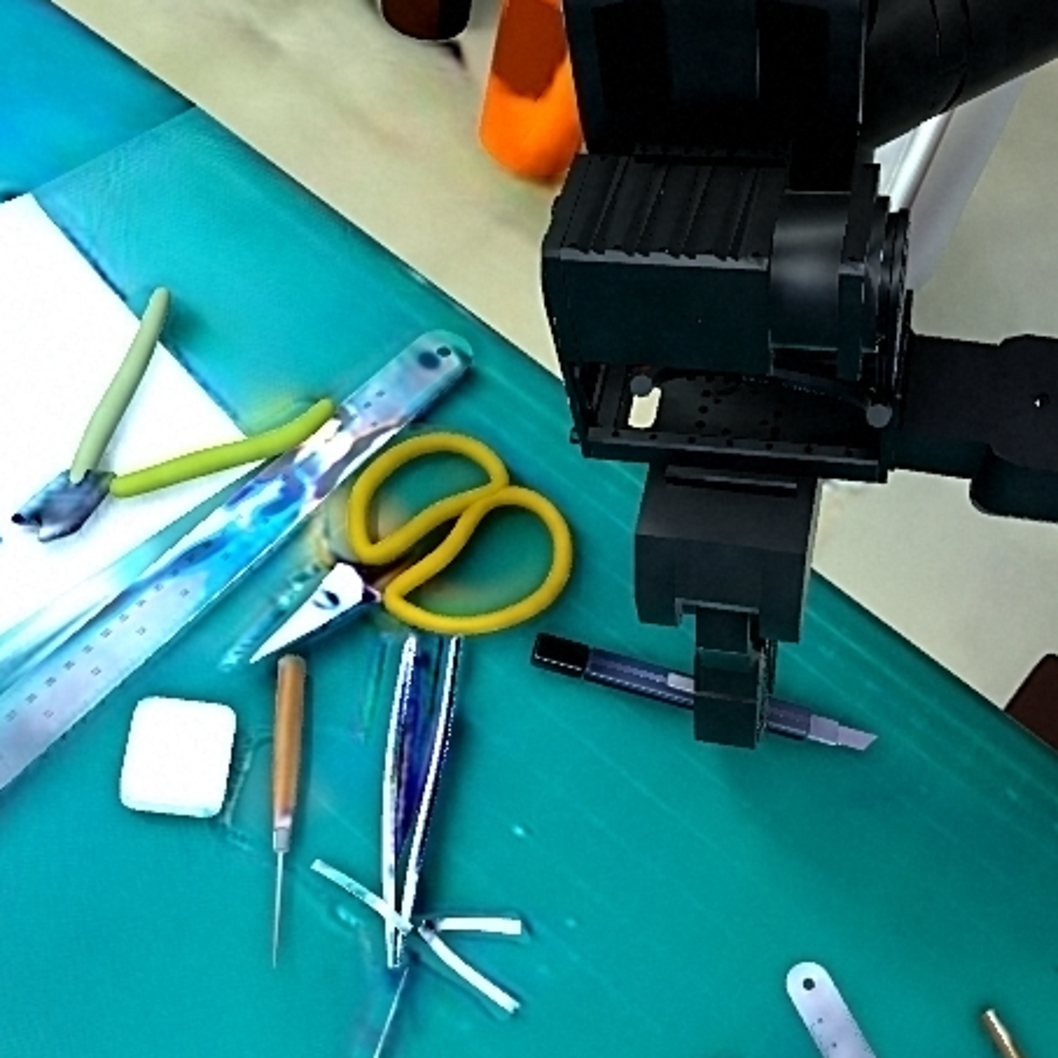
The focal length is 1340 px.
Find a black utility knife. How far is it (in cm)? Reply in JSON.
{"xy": [683, 687], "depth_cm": 58.6}
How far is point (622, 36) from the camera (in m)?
0.356
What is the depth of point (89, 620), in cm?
56.4
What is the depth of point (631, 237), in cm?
34.9
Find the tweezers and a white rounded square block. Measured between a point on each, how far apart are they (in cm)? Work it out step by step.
Tweezers: pixel (419, 767), depth: about 55.2 cm
White rounded square block: pixel (159, 769), depth: about 52.3 cm
Offset across the image: about 9.7 cm
Depth offset = 55.2 - 52.3 = 2.9 cm
Distance = sqrt(offset across the image^2 + depth offset^2) = sqrt(9.7^2 + 2.9^2) = 10.1 cm
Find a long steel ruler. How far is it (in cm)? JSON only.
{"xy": [213, 552], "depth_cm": 59.3}
